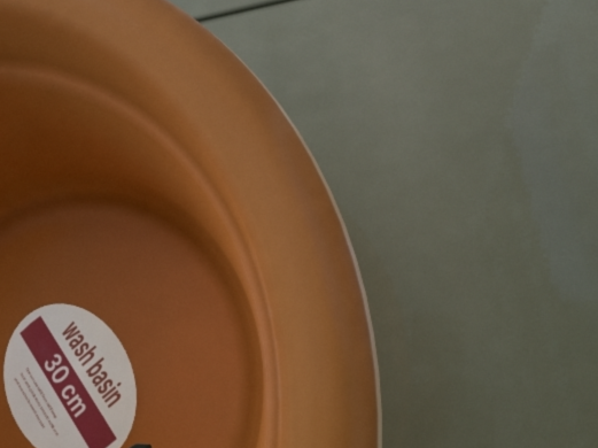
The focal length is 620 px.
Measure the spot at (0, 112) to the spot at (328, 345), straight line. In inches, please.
~7.0 inches

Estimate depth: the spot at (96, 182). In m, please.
~0.292 metres

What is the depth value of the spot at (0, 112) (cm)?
~24.8 centimetres

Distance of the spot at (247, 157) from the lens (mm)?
~163 millimetres

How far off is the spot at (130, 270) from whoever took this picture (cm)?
~28.8 centimetres

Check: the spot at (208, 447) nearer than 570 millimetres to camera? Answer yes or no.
yes

